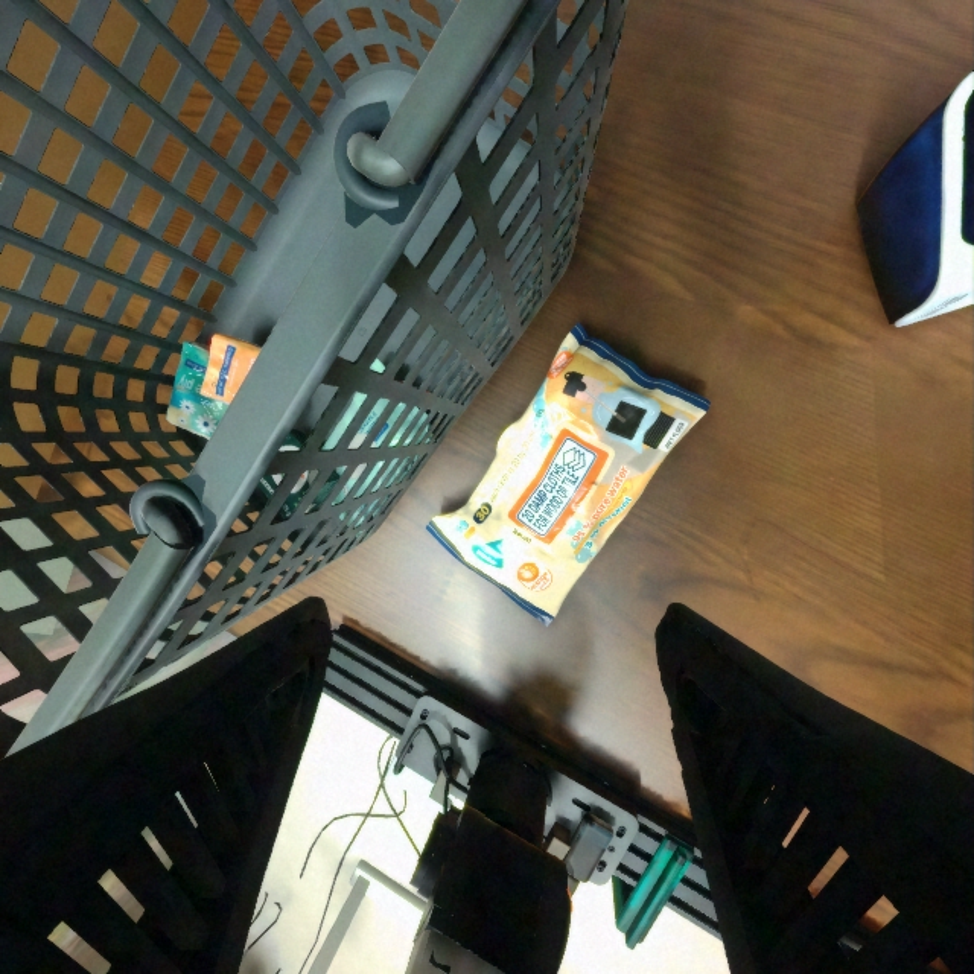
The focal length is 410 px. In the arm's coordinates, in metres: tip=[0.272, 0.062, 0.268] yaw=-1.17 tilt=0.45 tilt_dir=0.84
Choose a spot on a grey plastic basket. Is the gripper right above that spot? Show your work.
Grey plastic basket: at (375, 245)
Where the gripper would land: (553, 509)
Error right in the image ~ -0.026 m
Error up in the image ~ 0.084 m
Image right, in the arm's axes = (cos(yaw), sin(yaw)) = (cos(-1.17), sin(-1.17)) = (0.390, -0.921)
Image up, in the arm's axes = (-sin(yaw), cos(yaw)) = (0.921, 0.390)
Move = error right * image right + error up * image up = -0.026 * (0.390, -0.921) + 0.084 * (0.921, 0.390) = (0.067, 0.057) m
New position = tip + move = (0.272, 0.062) + (0.067, 0.057) = (0.339, 0.119) m
Distance to move = sqrt(0.067**2 + 0.057**2) = 0.088 m
Lined up (within 0.02 m)? 0.088 >= 0.02, so no
